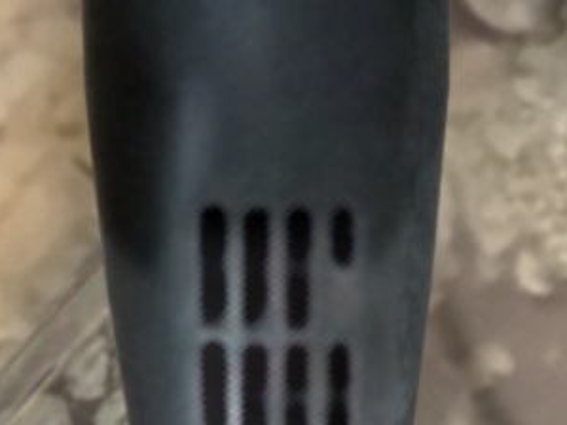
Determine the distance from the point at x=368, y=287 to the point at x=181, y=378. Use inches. That's roughly 1.3 inches.
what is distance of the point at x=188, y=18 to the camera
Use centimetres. The point at x=188, y=18 sits about 13.3 centimetres away.
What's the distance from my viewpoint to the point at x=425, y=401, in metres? It's about 0.345 metres away.
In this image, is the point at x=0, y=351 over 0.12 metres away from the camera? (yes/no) yes
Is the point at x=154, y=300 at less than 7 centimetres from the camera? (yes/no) no
